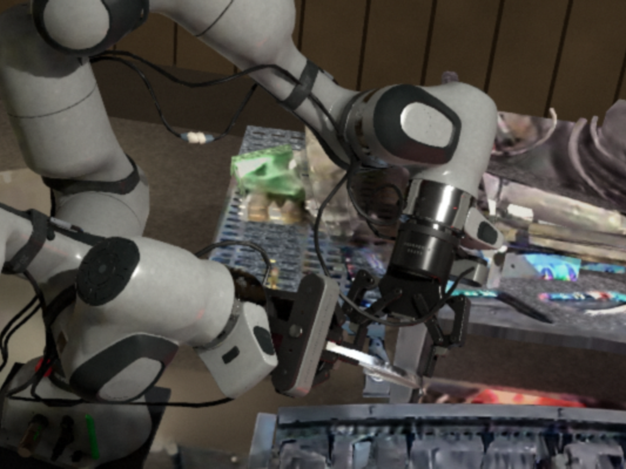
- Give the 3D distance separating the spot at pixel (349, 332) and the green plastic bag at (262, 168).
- about 0.42 m
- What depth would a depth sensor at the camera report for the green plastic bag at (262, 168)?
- about 2.15 m
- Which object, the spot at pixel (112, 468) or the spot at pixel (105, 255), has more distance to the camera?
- the spot at pixel (112, 468)
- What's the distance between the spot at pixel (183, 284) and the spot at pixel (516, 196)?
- about 1.10 m
